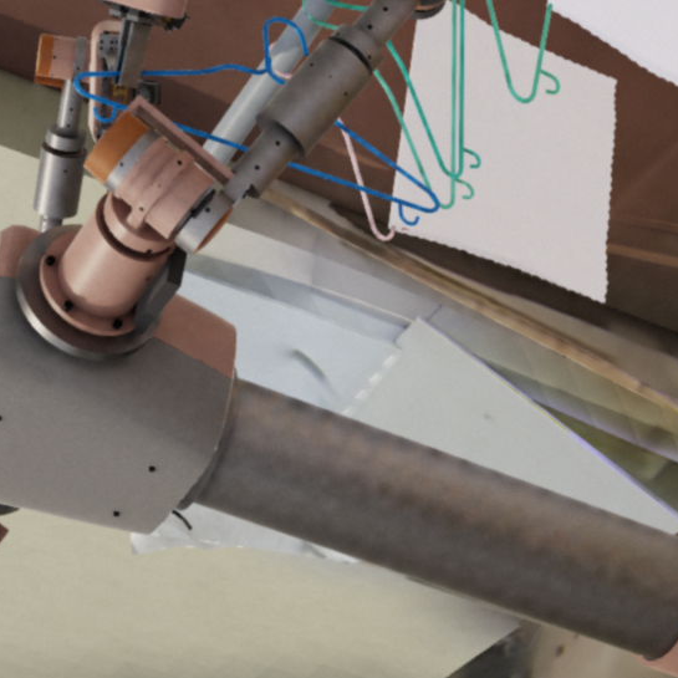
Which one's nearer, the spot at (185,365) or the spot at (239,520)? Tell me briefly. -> The spot at (185,365) is nearer the lens.
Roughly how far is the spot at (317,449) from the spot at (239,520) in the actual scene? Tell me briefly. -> Estimated: 2.9 ft.
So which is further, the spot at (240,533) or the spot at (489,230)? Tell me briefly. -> I'd go with the spot at (240,533).
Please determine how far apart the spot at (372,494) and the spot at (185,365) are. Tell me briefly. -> That's roughly 0.9 ft.
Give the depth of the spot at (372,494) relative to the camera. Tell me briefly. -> Maybe 9.2 ft.
